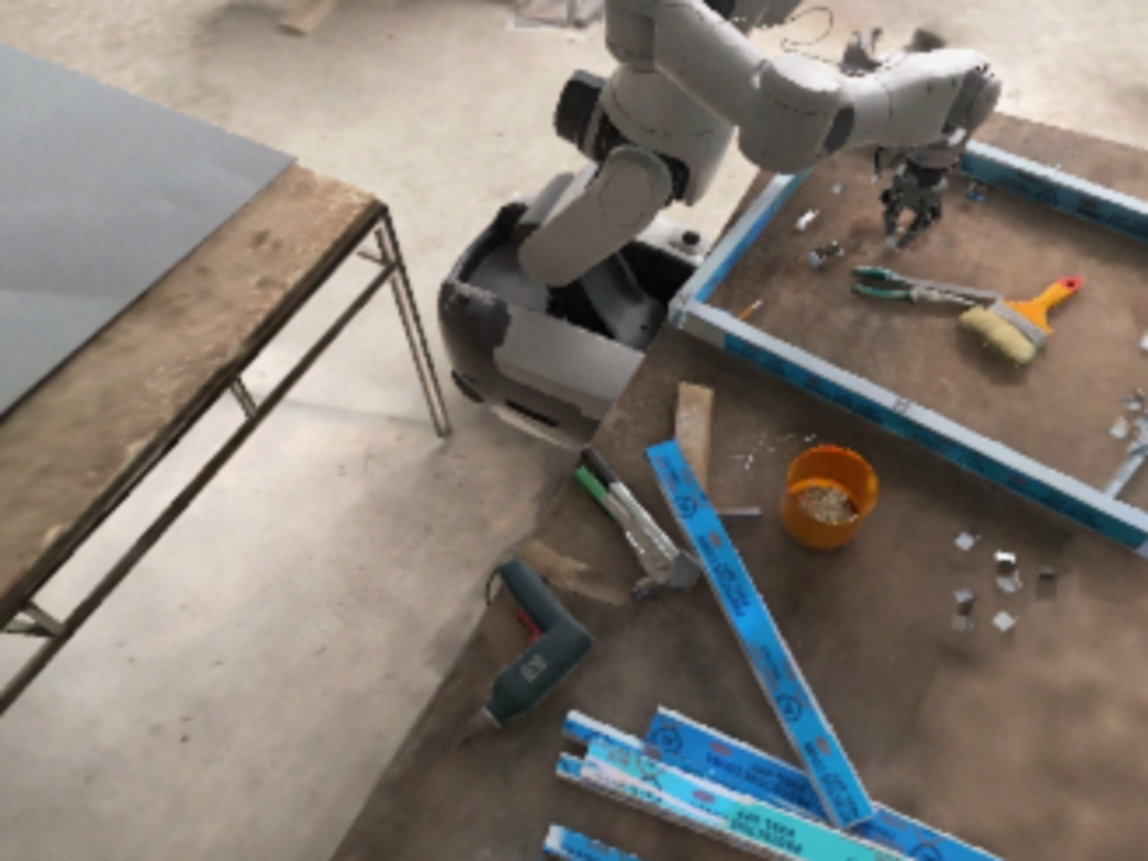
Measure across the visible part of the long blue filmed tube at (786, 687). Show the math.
Actual span ~ 53.6 cm
Edges: (660, 445), (856, 822)
Span in pixels = sqrt((856 - 660)**2 + (822 - 445)**2) = 425 px
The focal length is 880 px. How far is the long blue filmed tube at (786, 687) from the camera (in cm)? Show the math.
Distance = focal length * actual span / span in pixels = 880 * 53.6 / 425 = 111.0 cm
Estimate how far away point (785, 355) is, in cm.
133.5
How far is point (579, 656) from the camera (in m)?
1.12
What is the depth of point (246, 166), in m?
1.73
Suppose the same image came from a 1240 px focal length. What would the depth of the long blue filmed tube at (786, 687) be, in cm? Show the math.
Distance = focal length * actual span / span in pixels = 1240 * 53.6 / 425 = 156.4 cm
